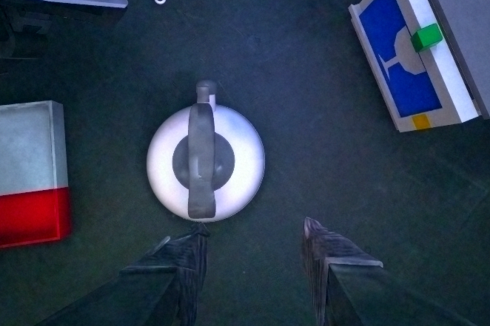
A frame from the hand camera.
Pixel (4, 148) is located 37.1 cm from the end effector's fingertips.
The left/right gap between the gripper fingers and pixel (55, 74) measures 22.2 cm to the left.
Moving straight along its axis, the tool tip reaches the level of pixel (55, 74) after 30.7 cm.
